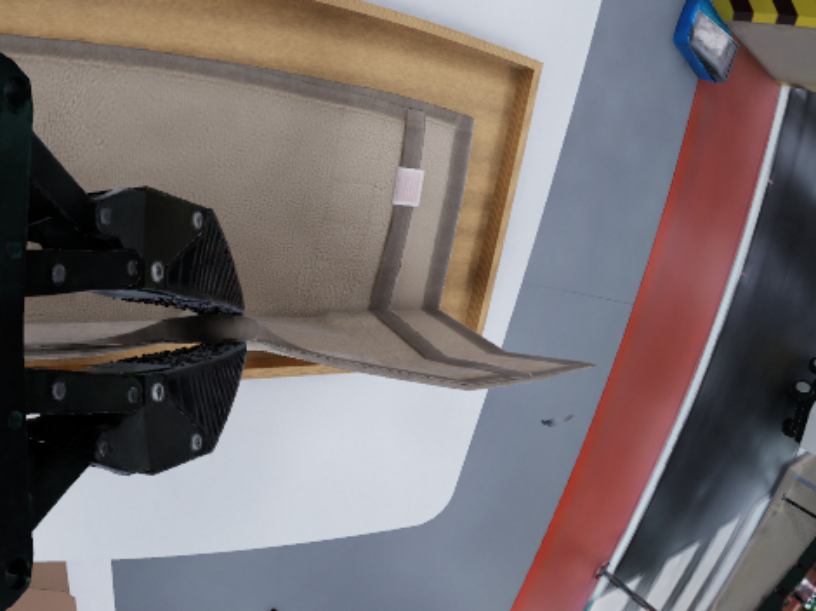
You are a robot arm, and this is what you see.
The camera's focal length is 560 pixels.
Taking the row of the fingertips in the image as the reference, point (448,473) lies below it.
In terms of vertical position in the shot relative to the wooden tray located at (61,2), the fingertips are further down.
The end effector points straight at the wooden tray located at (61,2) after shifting 14 cm left and 18 cm up.
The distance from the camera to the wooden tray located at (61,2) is 23 cm.
